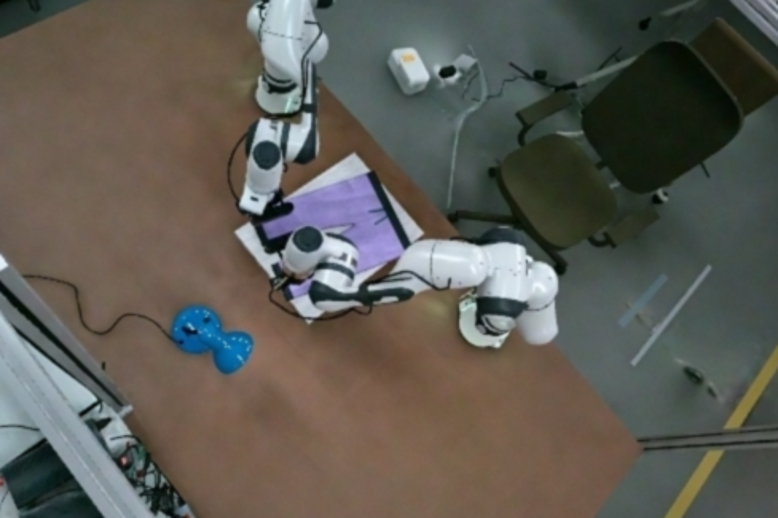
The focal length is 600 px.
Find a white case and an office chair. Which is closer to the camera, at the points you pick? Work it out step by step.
White case: at (416, 78), depth ~ 308.7 cm
Office chair: at (630, 113), depth ~ 238.8 cm
Depths: 238.8 < 308.7
Closer to the camera: office chair
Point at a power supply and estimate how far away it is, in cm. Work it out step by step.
Pixel: (39, 470)
Edge pixels: (23, 454), (46, 493)
Size in pixels = sqrt((46 - 23)**2 + (493 - 454)**2) = 45 px
Actual size ~ 11.4 cm
Depth = focal length * actual size / size in pixels = 600 * 11.4 / 45 = 152.0 cm
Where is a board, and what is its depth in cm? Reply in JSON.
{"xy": [348, 166], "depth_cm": 199.6}
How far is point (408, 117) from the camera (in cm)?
311.5
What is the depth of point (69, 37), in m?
2.029
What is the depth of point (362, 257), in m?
1.886
